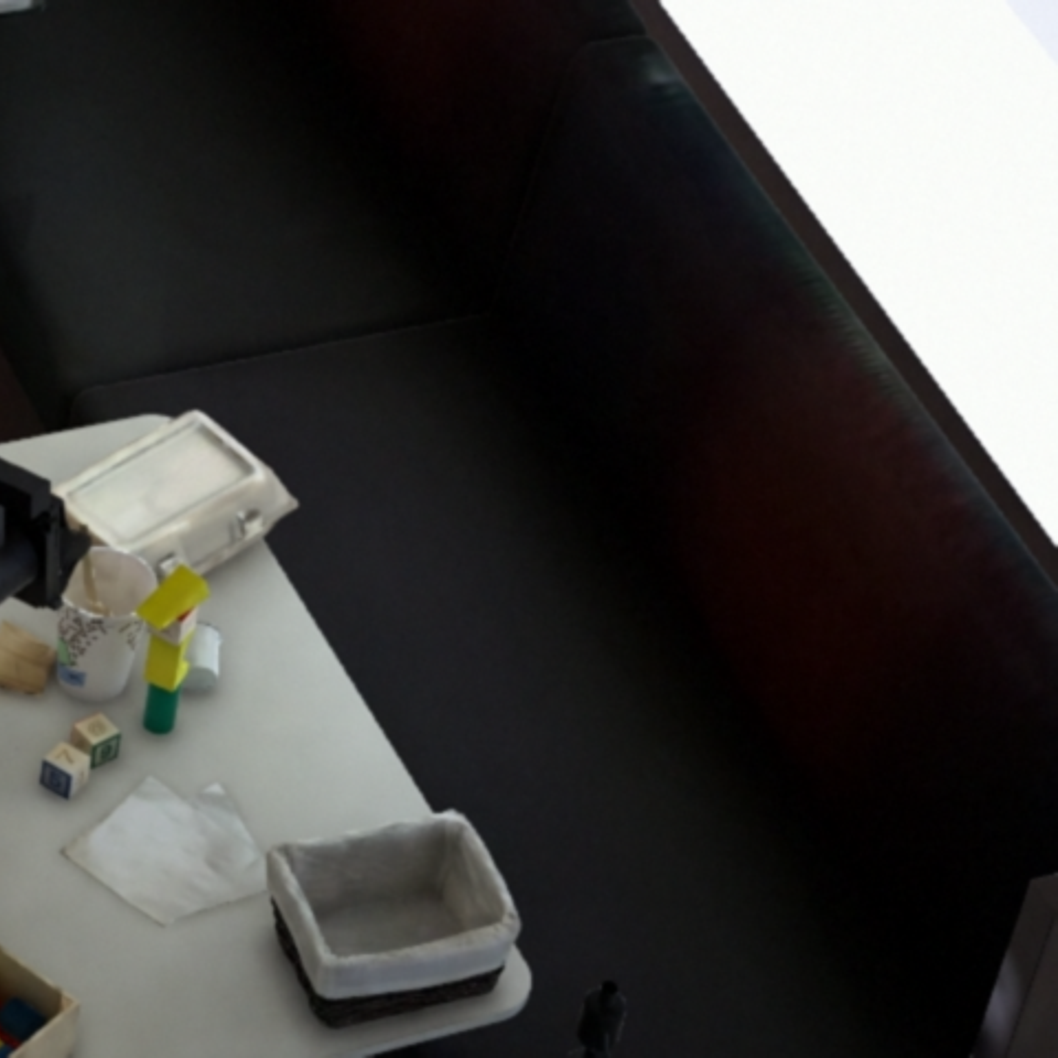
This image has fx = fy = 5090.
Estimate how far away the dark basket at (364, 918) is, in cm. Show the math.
Real span ≈ 19.5 cm
Edge pixels: (278, 943), (506, 889)
Apparent span = √((506 − 278)² + (943 − 889)²) = 234 px
Depth = focal length × real span / apparent span = 5090 × 19.5 / 234 = 424.2 cm
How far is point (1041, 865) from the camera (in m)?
4.462
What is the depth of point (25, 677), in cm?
439.9
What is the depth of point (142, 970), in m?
4.183
